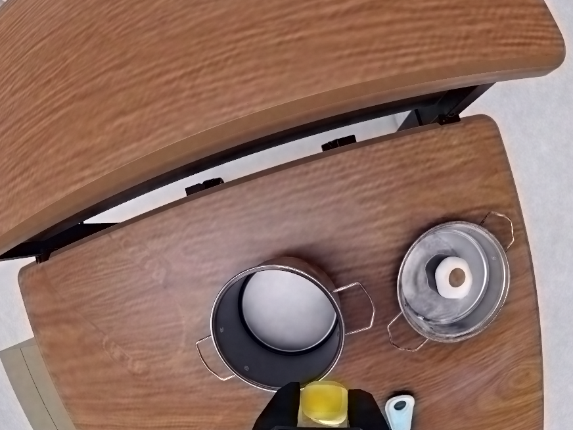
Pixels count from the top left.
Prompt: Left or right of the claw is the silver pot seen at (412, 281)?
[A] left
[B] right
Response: [B]

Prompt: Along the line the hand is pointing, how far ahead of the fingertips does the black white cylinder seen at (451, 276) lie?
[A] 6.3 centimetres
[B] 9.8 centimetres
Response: [B]

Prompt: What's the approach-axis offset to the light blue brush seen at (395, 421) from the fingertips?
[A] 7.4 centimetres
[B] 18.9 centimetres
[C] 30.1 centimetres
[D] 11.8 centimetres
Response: [D]

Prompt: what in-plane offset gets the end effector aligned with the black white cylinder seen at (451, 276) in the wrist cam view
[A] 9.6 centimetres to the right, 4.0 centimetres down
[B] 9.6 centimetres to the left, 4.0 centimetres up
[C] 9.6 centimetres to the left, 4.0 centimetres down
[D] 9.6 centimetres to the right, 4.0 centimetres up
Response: [D]

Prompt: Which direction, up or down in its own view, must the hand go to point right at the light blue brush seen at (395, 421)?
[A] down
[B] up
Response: [A]

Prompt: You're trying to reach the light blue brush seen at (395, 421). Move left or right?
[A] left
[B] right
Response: [B]

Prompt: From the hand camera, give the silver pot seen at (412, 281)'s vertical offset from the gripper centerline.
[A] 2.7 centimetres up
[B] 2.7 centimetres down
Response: [A]

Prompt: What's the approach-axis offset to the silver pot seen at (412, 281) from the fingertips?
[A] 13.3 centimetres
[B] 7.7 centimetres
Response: [A]

